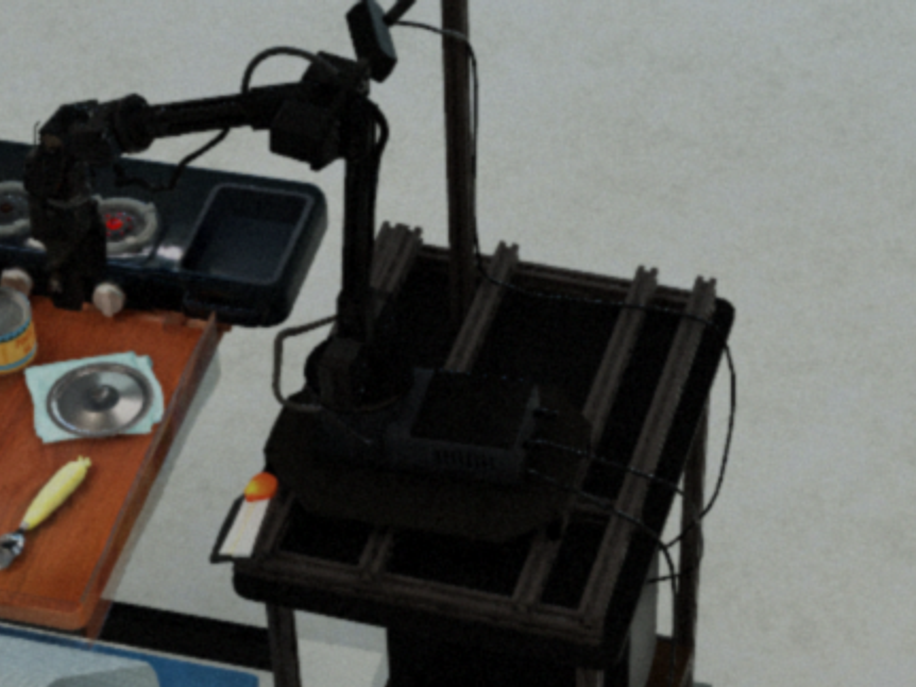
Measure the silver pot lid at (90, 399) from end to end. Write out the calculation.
Actual span ≈ 9.8 cm
Endpoints: (47, 399), (153, 399)
Apparent span = 153 − 47 = 106 px
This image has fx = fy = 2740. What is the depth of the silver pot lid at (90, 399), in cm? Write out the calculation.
Depth = focal length × actual span ÷ apparent span = 2740 × 9.8 ÷ 106 = 253.3 cm
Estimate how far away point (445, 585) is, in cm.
241.3
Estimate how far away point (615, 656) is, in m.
2.378
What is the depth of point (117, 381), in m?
2.561
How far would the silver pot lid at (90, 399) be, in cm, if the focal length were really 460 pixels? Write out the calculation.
Depth = focal length × actual span ÷ apparent span = 460 × 9.8 ÷ 106 = 42.5 cm
